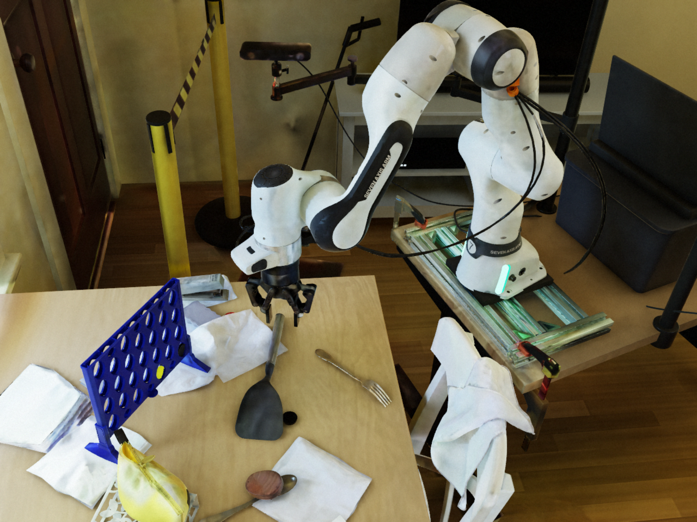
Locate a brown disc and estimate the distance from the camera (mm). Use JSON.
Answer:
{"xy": [256, 482], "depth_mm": 1281}

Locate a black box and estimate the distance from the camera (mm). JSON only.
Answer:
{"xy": [654, 148], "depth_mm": 1698}

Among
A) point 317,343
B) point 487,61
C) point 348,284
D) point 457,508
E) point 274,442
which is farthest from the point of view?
point 457,508

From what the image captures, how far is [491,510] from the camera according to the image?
46.48 inches

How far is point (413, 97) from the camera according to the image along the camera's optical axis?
1.202 meters

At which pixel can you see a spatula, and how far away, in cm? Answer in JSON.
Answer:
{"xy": [263, 397], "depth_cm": 141.8}

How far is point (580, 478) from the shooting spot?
2198 millimetres

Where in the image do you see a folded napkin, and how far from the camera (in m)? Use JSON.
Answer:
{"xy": [48, 403], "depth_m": 1.412}

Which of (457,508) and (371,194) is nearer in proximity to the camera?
(371,194)

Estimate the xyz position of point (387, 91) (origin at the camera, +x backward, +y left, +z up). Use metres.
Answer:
(-1.198, -0.066, 0.289)

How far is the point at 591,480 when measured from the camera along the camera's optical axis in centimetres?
219.3

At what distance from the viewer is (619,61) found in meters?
1.698

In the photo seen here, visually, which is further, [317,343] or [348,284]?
[348,284]

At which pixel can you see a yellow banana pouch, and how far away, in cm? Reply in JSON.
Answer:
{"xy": [148, 483], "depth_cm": 121.1}

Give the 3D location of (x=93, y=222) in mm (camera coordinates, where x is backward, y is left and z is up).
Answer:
(-2880, 1039, 157)

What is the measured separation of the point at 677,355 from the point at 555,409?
1.907 feet

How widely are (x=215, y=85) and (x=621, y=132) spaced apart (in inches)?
59.69

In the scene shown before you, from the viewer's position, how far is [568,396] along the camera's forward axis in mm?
2451

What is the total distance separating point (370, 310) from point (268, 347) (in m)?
0.265

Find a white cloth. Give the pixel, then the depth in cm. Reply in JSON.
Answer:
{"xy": [468, 428], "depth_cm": 126.2}

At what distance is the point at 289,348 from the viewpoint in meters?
1.569

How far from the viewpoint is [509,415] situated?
1.244 meters

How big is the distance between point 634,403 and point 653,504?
15.38 inches
